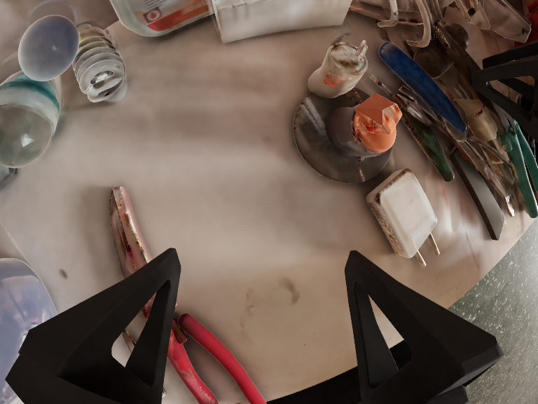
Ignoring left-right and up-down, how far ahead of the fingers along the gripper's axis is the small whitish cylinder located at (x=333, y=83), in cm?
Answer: 9.1
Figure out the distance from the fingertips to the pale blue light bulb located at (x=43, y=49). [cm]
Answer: 21.8
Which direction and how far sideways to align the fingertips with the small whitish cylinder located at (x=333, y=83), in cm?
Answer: 4.8 right
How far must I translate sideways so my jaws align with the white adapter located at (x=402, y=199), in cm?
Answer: 10.4 right
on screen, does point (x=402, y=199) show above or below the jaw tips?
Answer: above
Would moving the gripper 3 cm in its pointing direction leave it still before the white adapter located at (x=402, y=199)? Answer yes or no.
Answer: yes
